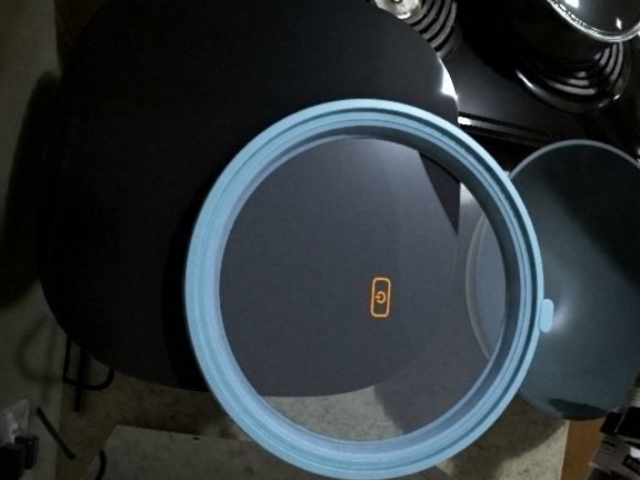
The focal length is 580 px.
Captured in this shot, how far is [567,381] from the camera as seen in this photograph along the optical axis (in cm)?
62.5

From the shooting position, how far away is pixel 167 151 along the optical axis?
1.046ft

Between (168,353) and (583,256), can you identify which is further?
(583,256)

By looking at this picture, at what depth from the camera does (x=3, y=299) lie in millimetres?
355

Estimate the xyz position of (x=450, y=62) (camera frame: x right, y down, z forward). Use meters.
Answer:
(0.151, -0.201, 0.637)

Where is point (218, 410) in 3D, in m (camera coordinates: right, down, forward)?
(-0.107, 0.183, 0.600)

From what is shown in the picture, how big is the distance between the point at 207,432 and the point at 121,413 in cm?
9.3

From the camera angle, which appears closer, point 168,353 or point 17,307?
point 168,353

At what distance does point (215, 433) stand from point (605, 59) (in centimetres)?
65.7

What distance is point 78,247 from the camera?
0.989ft

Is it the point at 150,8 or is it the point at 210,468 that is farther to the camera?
the point at 210,468

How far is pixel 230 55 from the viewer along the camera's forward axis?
33.3cm

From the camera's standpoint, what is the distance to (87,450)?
56.7 cm

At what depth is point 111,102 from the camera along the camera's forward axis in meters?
0.313

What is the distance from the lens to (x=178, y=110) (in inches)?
12.70

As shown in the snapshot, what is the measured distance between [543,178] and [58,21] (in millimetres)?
528

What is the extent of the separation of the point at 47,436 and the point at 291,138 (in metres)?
0.403

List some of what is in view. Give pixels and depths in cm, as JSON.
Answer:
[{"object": "pot", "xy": [547, 40], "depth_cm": 61.3}, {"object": "round disc", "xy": [306, 177], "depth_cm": 33.8}]
